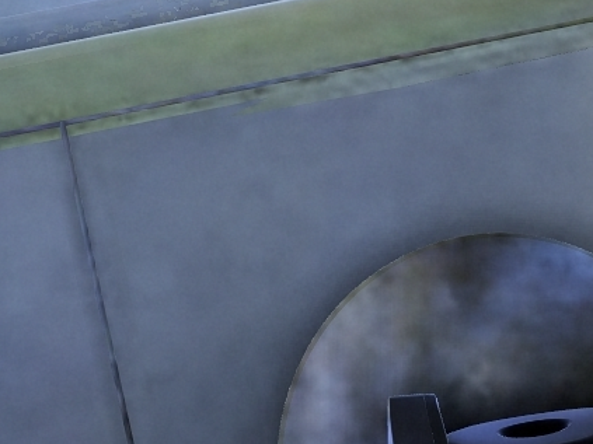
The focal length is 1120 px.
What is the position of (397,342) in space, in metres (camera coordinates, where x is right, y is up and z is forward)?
(0.016, -0.019, 0.181)

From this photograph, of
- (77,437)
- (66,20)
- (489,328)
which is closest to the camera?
(489,328)

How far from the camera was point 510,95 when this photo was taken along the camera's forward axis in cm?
21.5

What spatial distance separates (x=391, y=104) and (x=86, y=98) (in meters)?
0.057

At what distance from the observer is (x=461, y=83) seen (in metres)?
0.215

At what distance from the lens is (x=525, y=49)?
21.5 centimetres

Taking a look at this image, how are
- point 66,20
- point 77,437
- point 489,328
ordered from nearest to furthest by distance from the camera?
1. point 489,328
2. point 77,437
3. point 66,20

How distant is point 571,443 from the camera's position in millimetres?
147

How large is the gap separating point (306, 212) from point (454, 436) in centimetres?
6.4

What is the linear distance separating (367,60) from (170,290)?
0.057m

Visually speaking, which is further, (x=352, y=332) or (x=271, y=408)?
(x=271, y=408)

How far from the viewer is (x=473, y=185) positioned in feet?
0.702

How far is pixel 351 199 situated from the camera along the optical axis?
0.698ft

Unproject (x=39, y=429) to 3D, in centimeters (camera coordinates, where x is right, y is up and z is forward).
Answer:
(-4.6, -3.8, 20.8)

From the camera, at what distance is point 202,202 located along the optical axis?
8.32 inches

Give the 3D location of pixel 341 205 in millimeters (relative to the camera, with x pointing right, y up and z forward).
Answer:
(8, 3, 213)

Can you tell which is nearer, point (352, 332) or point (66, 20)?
point (352, 332)

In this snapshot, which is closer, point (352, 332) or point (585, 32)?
point (352, 332)

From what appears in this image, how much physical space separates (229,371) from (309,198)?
0.036m

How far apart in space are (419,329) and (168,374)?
53 millimetres

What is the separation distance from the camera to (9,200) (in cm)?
21.0

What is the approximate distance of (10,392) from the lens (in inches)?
8.19

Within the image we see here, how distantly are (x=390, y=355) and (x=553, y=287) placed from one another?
0.097 ft
